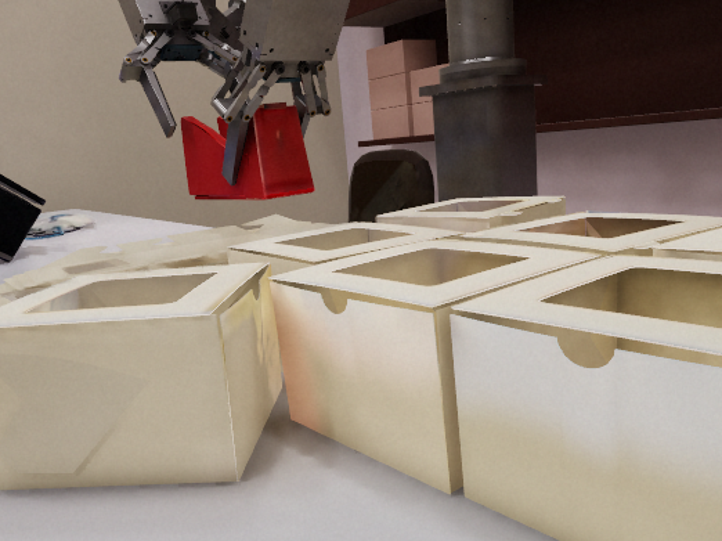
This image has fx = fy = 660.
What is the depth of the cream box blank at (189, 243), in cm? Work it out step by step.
True span ≈ 43.9 cm
Opposite edges: (25, 273), (310, 222)
Span in pixels = √((310 - 25)² + (273 - 222)²) = 290 px
Distance = focal length × true span / span in pixels = 660 × 43.9 / 290 = 99.9 cm
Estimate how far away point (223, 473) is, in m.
0.327
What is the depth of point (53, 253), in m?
1.287
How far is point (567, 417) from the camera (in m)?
0.237
